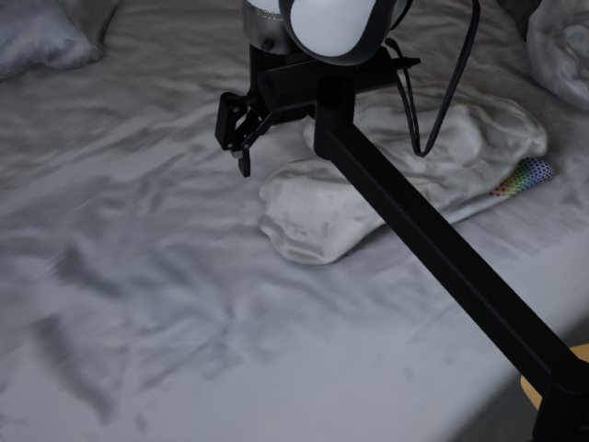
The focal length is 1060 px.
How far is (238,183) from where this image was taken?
1.351 metres

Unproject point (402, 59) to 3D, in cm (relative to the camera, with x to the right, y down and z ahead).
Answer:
(10.8, -16.1, 105.3)

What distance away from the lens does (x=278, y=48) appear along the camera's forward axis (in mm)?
1033

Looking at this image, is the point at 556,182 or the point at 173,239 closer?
the point at 173,239

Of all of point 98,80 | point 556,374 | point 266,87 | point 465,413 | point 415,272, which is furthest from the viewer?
point 98,80

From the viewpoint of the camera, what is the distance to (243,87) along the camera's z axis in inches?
59.50

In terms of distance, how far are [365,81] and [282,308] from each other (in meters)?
0.296

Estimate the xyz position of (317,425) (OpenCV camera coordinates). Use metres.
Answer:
(0.023, 0.206, 1.064)

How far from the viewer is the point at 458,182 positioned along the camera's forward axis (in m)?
1.276

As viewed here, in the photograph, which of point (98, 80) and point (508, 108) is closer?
point (508, 108)

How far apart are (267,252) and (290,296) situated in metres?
0.077

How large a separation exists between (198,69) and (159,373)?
0.576 metres

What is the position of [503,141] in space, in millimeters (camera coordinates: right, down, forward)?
(266, -101, 1340)

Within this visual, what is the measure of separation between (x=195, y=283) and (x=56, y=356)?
182 millimetres

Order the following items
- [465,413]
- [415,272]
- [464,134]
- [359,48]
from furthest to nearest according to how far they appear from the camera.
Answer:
[464,134]
[415,272]
[465,413]
[359,48]

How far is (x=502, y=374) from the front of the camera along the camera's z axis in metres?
1.134

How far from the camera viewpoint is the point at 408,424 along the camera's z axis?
107.2 cm

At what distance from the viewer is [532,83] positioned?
5.085 ft

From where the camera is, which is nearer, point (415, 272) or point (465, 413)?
point (465, 413)

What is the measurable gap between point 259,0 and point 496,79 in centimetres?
64.2

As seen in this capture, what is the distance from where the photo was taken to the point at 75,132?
4.671 ft

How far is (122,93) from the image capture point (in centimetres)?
149.3

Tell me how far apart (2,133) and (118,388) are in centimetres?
48.6
